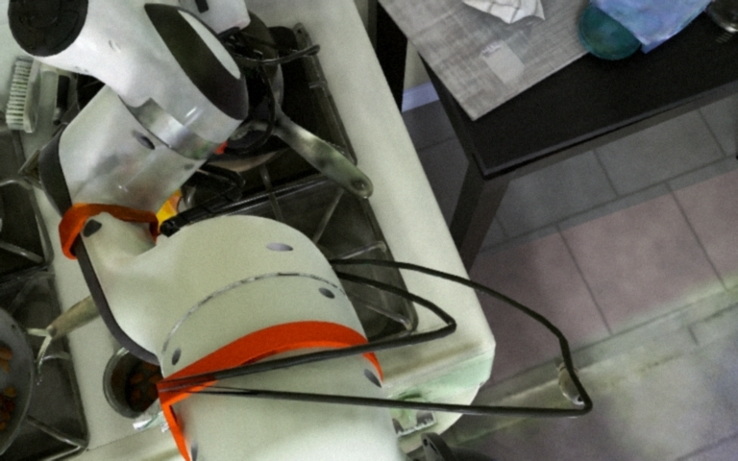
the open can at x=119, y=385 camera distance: 84.3 centimeters
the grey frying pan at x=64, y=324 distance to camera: 78.7 centimeters
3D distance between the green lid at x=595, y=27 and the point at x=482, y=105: 22.2 centimeters
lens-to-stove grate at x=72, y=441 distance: 81.5 centimeters
